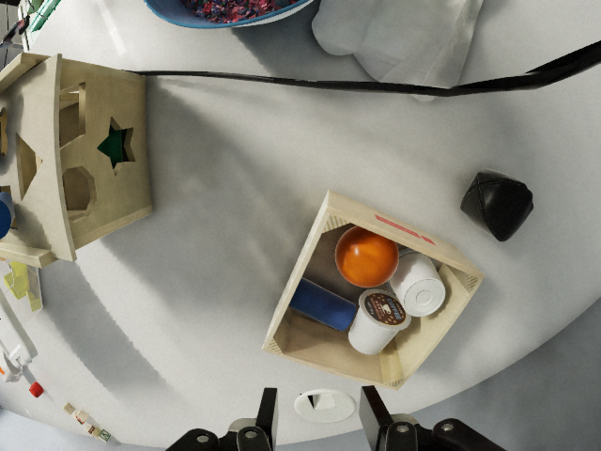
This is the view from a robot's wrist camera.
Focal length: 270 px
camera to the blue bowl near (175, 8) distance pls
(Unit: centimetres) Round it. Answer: 15 centimetres.
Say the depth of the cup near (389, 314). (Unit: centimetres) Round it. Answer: 21 centimetres.
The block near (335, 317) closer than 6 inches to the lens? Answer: No.
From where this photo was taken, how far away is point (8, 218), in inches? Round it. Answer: 4 inches.
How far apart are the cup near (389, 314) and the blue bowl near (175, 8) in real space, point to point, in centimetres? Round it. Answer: 31 centimetres.
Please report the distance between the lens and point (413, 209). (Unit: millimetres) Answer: 223 millimetres.
